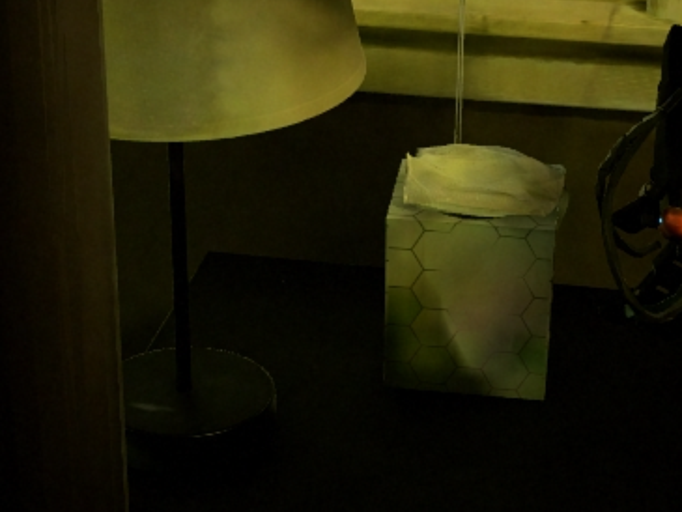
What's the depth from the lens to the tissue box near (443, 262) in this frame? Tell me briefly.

It's roughly 1.132 metres from the lens.

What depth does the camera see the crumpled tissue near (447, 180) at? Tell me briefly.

1.142 metres or so.

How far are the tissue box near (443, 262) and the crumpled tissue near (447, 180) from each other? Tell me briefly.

Estimated: 0.055 metres.

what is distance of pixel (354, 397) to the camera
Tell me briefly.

Estimated at 1.170 metres.

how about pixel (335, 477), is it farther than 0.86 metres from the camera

yes

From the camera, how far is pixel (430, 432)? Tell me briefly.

I'd say 1.128 metres.

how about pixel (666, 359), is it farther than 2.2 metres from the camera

no

